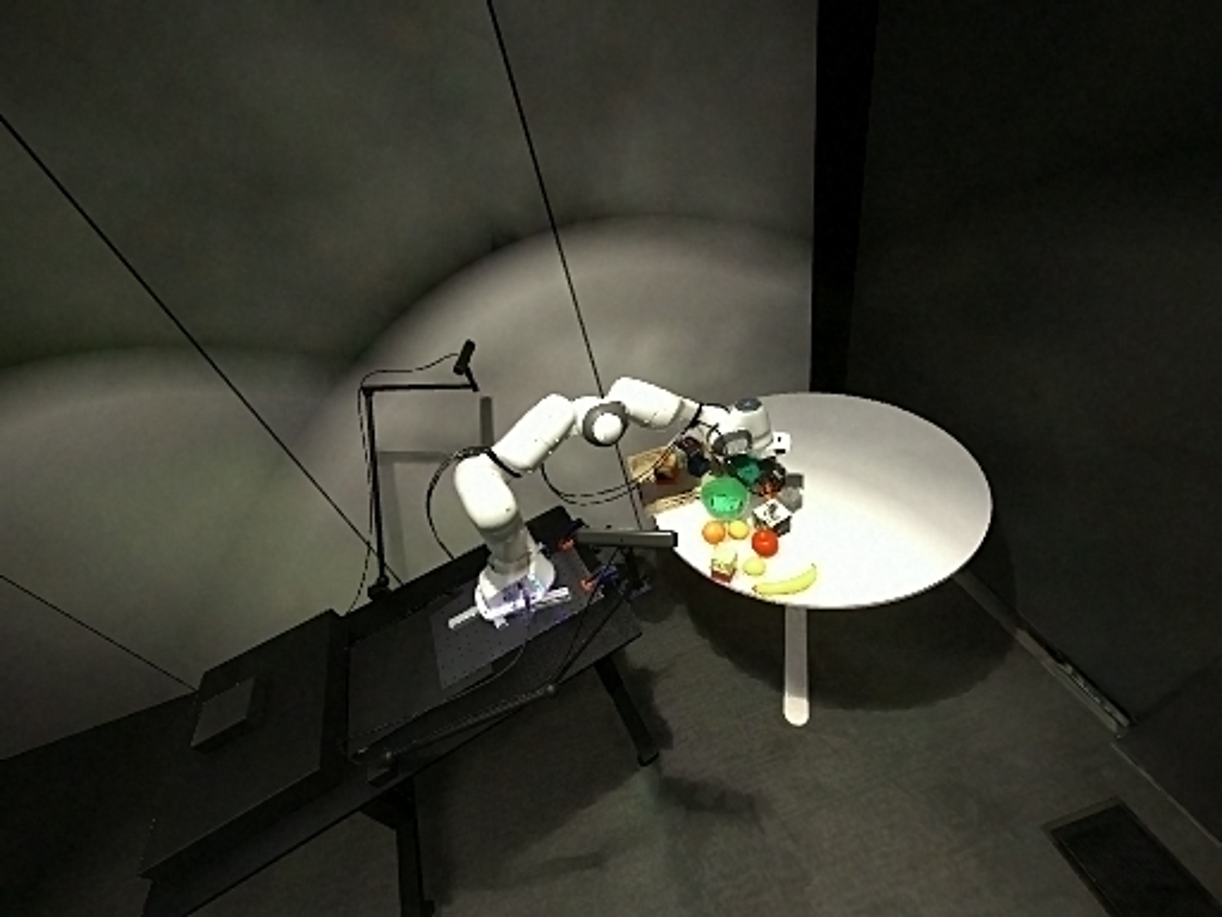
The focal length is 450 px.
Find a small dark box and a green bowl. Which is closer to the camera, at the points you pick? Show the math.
Small dark box: pixel (227, 722), depth ≈ 102.3 cm
Green bowl: pixel (736, 485), depth ≈ 142.1 cm
Comparison: 102.3 < 142.1
Closer: small dark box
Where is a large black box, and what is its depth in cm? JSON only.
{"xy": [299, 755], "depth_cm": 97.1}
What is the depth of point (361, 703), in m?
1.125
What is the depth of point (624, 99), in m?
1.372
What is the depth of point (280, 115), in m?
1.221
